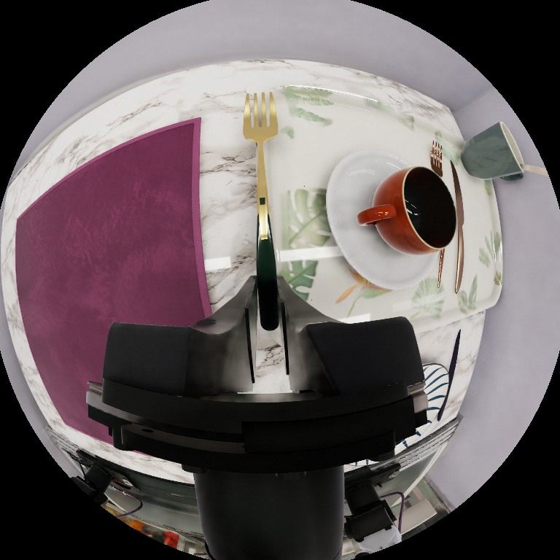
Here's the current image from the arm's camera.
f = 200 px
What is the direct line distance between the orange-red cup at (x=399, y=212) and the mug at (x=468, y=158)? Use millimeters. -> 270 mm
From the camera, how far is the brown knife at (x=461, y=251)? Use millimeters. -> 203 mm
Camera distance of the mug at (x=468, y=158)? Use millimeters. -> 176 mm
